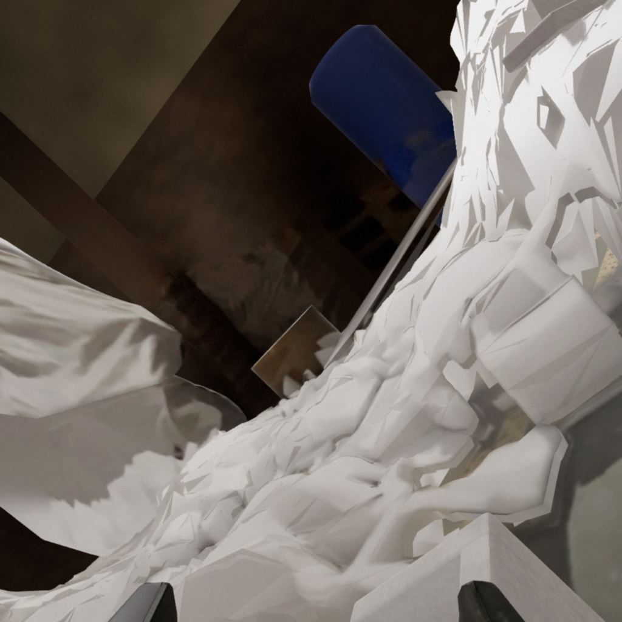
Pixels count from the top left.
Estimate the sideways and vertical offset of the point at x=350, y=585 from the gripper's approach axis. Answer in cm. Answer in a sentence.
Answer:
The in-plane displacement from the gripper axis to the point at x=350, y=585 amounts to 2.5 cm to the right and 29.2 cm down.
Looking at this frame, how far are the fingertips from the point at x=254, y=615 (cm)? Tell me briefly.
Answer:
Estimated at 37.3 cm.
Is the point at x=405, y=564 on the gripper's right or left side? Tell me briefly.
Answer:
Right, that's it.
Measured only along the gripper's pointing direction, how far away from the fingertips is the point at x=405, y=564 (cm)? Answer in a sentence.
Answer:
The point at x=405, y=564 is 25.0 cm ahead.
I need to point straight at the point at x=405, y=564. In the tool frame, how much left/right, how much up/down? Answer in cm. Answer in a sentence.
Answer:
In gripper coordinates, pointing the fingers straight at the point at x=405, y=564 calls for a shift of 6.6 cm to the right and 27.2 cm down.
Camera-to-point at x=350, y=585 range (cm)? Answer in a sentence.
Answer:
The camera is 44.1 cm from the point at x=350, y=585.
